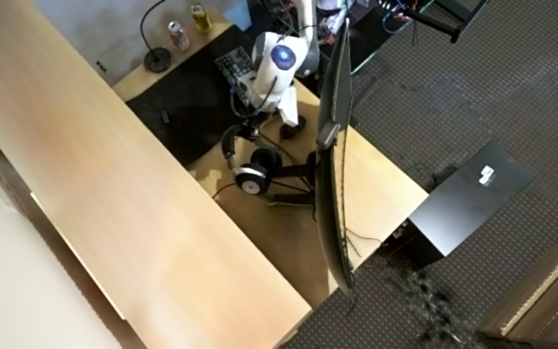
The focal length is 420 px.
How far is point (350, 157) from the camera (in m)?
1.59
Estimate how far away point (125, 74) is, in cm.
225.9
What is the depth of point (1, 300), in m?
0.57
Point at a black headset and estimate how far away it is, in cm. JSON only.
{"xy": [254, 177], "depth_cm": 120.1}
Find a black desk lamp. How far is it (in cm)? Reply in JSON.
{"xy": [159, 64], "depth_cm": 178.4}
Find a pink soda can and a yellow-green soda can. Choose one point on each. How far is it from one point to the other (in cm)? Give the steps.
Pink soda can: pixel (180, 41), depth ~ 175.6 cm
Yellow-green soda can: pixel (204, 23), depth ~ 178.4 cm
Gap in the image plane ~ 12.6 cm
Depth gap = 178.4 - 175.6 = 2.8 cm
Total distance = sqrt(gap in the image plane**2 + depth gap**2) = sqrt(12.6**2 + 2.8**2) = 12.9 cm
